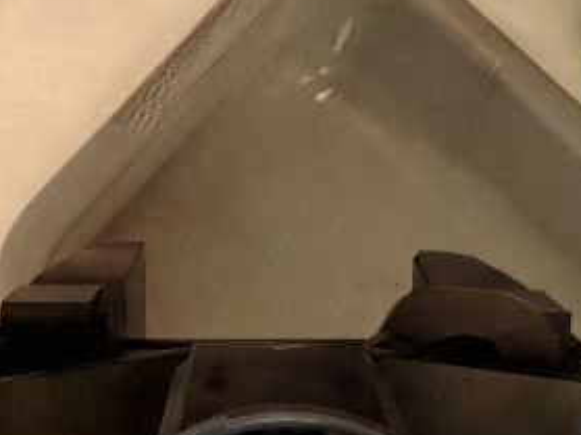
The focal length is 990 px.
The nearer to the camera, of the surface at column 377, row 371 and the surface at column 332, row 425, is the surface at column 332, row 425.
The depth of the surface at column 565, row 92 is 32.2 centimetres.
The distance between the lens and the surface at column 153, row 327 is 34.6 centimetres.
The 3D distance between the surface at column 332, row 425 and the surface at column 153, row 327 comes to 26.3 centimetres.
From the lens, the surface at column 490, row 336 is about 14.3 centimetres away.
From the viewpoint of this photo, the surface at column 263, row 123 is 36.5 centimetres away.
